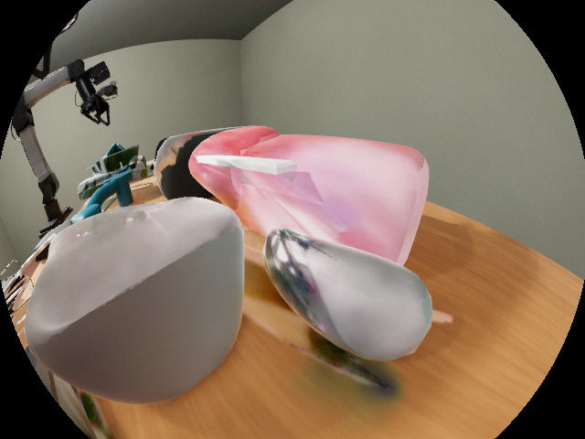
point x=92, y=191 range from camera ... 53 centimeters
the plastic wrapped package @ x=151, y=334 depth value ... 7 centimeters
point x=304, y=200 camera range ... 19 centimeters
